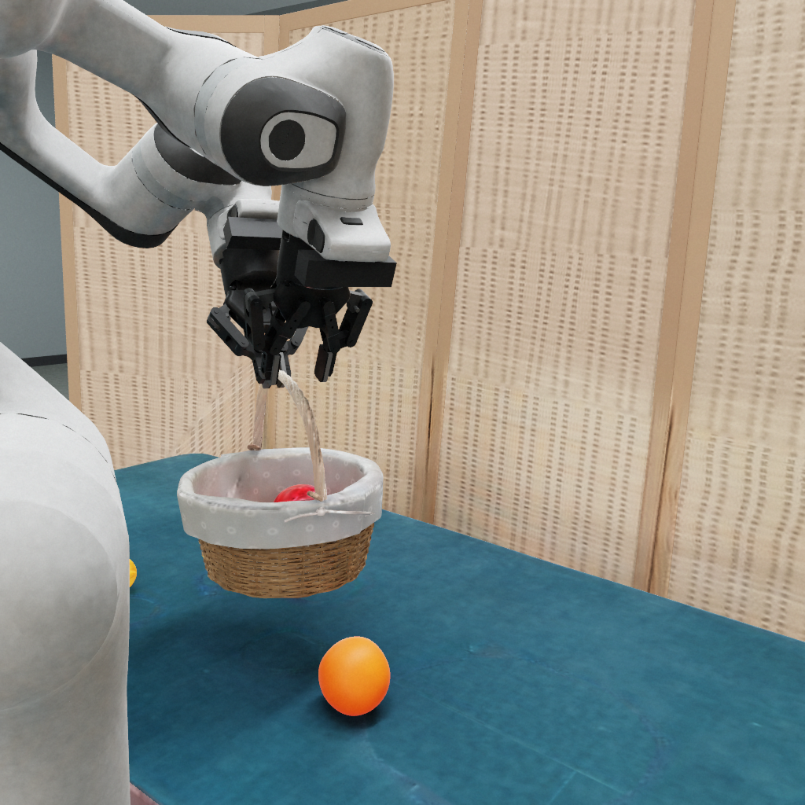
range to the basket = 31 inches
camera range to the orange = 30 inches
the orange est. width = 3 inches
